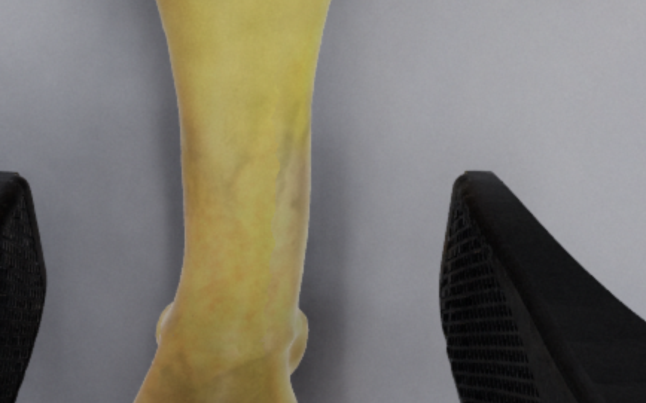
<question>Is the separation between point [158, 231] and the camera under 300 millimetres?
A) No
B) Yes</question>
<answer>B)</answer>
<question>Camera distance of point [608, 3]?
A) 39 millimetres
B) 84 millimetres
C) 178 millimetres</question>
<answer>C)</answer>
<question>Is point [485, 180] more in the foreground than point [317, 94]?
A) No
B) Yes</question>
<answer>B)</answer>
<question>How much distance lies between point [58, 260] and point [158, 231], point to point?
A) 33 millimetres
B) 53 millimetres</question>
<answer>A)</answer>
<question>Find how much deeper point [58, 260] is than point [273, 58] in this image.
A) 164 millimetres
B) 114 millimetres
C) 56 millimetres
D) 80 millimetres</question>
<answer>D)</answer>
